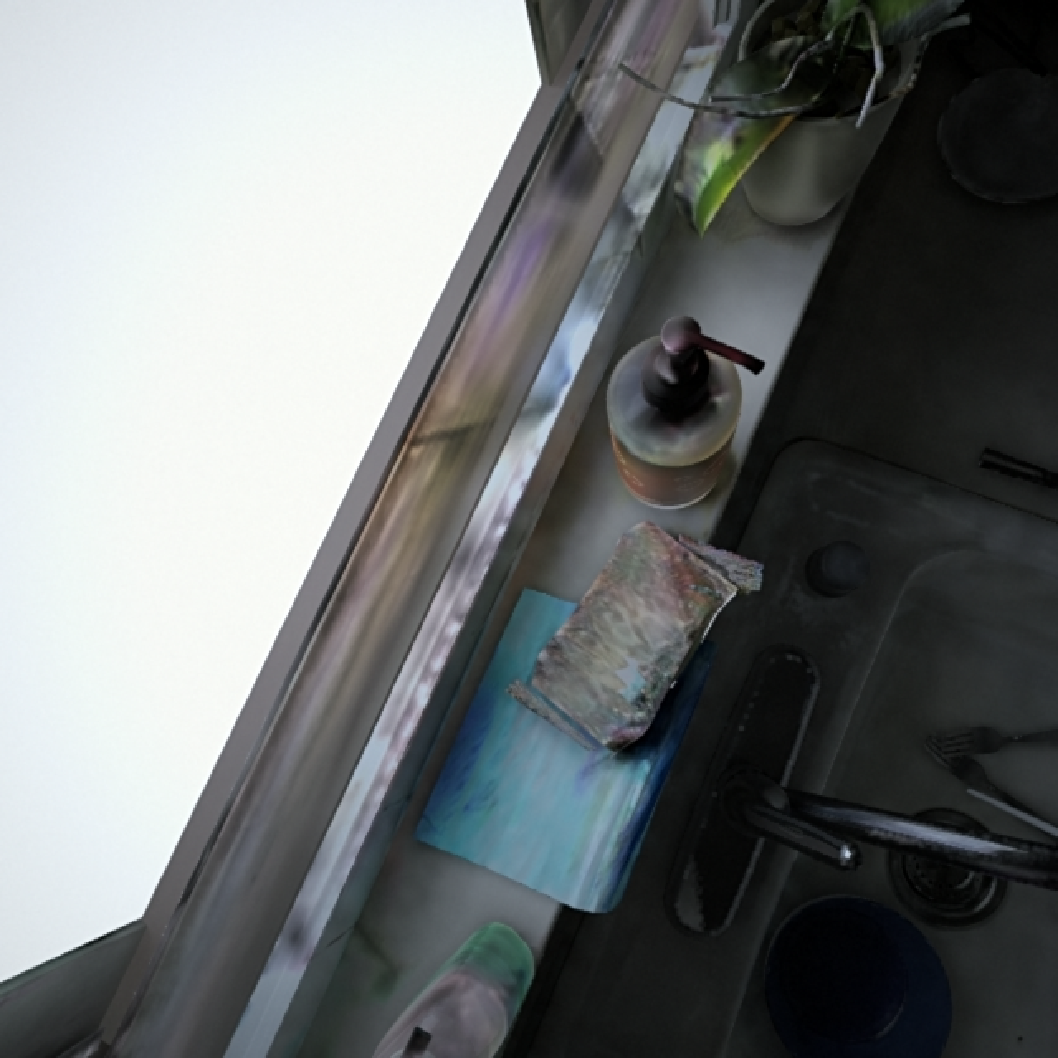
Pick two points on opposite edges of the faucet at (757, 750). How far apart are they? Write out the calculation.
True size ≈ 25.6 cm
Edge pixels: (687, 935), (797, 646)
Size in pixels = sqrt((797 - 687)^2 + (935 - 646)^2) = 309 px
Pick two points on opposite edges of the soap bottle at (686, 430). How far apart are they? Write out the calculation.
True size ≈ 6.2 cm
Edge pixels: (606, 405), (730, 445)
Size in pixels = sqrt((730 - 606)^2 + (445 - 405)^2) = 130 px
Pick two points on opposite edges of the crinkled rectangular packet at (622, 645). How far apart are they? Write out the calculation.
True size ≈ 12.1 cm
Edge pixels: (568, 713), (705, 544)
Size in pixels = sqrt((705 - 568)^2 + (713 - 544)^2) = 218 px
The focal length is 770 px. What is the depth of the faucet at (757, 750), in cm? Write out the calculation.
Depth = focal length * true size / size in pixels = 770 * 25.6 / 309 = 63.8 cm
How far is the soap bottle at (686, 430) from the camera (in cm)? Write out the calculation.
Depth = focal length * true size / size in pixels = 770 * 6.2 / 130 = 36.7 cm
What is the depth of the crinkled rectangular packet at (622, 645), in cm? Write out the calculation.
Depth = focal length * true size / size in pixels = 770 * 12.1 / 218 = 42.7 cm
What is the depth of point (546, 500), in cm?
47.4
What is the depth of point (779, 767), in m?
0.645
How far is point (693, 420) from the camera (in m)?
0.338
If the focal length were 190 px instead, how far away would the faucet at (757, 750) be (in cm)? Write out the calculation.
Depth = focal length * true size / size in pixels = 190 * 25.6 / 309 = 15.7 cm
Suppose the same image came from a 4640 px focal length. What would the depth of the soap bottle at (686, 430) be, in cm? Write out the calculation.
Depth = focal length * true size / size in pixels = 4640 * 6.2 / 130 = 221.3 cm
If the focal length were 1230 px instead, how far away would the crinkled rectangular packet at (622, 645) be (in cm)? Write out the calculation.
Depth = focal length * true size / size in pixels = 1230 * 12.1 / 218 = 68.3 cm
